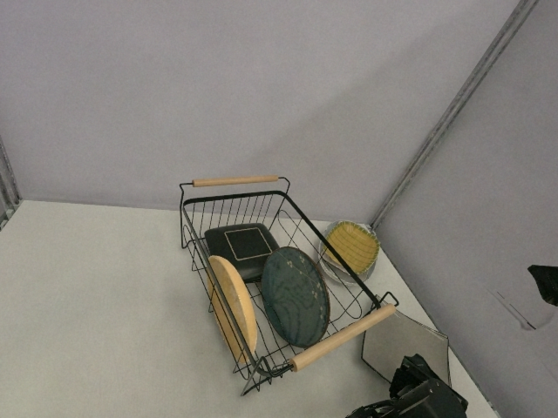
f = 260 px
Measured from the camera, is the point at (404, 413) farther than the point at (185, 387)?
A: No B: Yes
A
Find the depth of the point at (100, 313).
A: 20.0 centimeters B: 53.3 centimeters C: 12.3 centimeters D: 32.7 centimeters
B
Check: the round blue plate located at (302, 319) nearer than 90 centimeters to camera?
A: Yes B: No
A
Work out whether the point at (272, 394) or the black wire dish rack located at (341, 336) is the more distant one.
A: the black wire dish rack located at (341, 336) B: the point at (272, 394)
B
Tell me the distance between the camera and the point at (227, 248).
A: 29.6 centimeters B: 19.6 centimeters C: 67.5 centimeters D: 44.7 centimeters
C
Check whether the point at (274, 416) lies at a greater depth than the point at (290, 326).
A: No B: Yes
A
